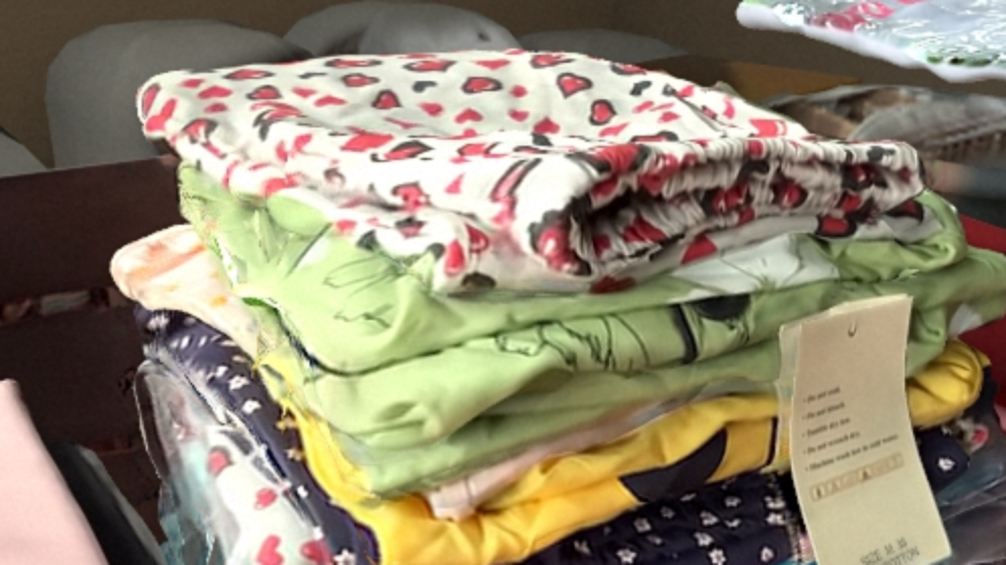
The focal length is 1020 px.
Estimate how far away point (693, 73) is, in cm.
185.9
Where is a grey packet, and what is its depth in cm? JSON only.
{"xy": [946, 37], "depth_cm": 44.4}
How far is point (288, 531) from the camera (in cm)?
31.4
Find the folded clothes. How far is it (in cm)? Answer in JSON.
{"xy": [869, 487], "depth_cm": 34.4}
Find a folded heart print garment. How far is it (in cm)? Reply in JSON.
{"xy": [496, 152], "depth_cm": 31.6}
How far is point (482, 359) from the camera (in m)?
0.280
